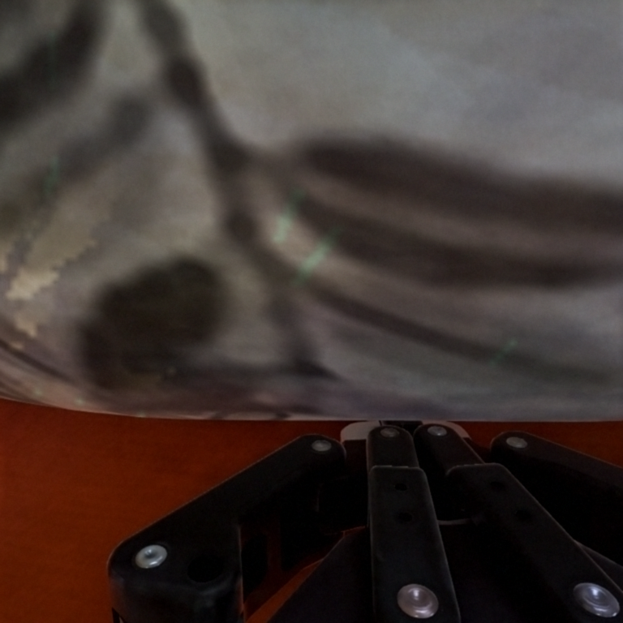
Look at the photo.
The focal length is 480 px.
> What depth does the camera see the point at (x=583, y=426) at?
6.3 inches
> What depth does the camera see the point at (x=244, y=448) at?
6.7 inches
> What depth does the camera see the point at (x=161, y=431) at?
7.0 inches
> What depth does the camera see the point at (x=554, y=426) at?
6.3 inches
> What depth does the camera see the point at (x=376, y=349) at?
2.8 inches
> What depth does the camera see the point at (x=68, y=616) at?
5.8 inches
